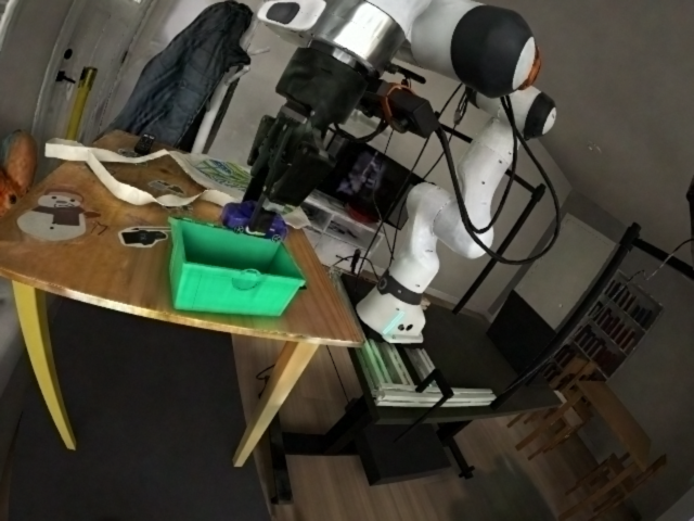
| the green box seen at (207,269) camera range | 26 centimeters |
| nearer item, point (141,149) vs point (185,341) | Point (141,149) |
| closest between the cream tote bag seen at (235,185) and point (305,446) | The cream tote bag seen at (235,185) |
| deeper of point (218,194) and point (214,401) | Point (214,401) |
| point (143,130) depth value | 73 centimeters |
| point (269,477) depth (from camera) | 96 centimeters |
